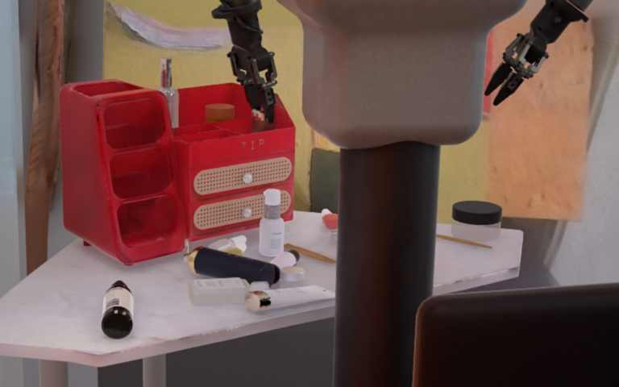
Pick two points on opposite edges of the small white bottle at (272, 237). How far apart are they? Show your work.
Physical span ≈ 5.9 cm
Endpoints: (272, 219), (272, 256)
Span in the image = 256 − 219 = 37 px
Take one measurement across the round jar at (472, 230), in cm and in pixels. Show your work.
Physical span ≈ 8.1 cm
Endpoints: (451, 229), (500, 232)
Span in the image = √((500 − 451)² + (232 − 229)²) = 49 px
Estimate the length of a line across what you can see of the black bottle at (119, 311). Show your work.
Physical span ≈ 3.9 cm
Endpoints: (102, 311), (132, 312)
Span in the image = √((132 − 102)² + (312 − 311)²) = 30 px
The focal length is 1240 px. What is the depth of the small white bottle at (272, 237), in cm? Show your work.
Distance from the camera = focal length × physical span / span in the image = 1240 × 5.9 / 37 = 197.7 cm
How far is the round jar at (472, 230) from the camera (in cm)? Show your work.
Distance from the camera = focal length × physical span / span in the image = 1240 × 8.1 / 49 = 205.0 cm
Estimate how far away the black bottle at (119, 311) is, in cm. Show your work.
Distance from the camera = focal length × physical span / span in the image = 1240 × 3.9 / 30 = 161.2 cm
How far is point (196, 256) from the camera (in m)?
1.840
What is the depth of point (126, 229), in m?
2.004
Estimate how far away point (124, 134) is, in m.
1.989
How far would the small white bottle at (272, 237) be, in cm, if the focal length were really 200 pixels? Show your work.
Distance from the camera = focal length × physical span / span in the image = 200 × 5.9 / 37 = 31.9 cm
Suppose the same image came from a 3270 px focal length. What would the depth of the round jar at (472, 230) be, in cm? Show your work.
Distance from the camera = focal length × physical span / span in the image = 3270 × 8.1 / 49 = 540.6 cm
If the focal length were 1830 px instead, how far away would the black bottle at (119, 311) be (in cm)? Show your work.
Distance from the camera = focal length × physical span / span in the image = 1830 × 3.9 / 30 = 237.9 cm
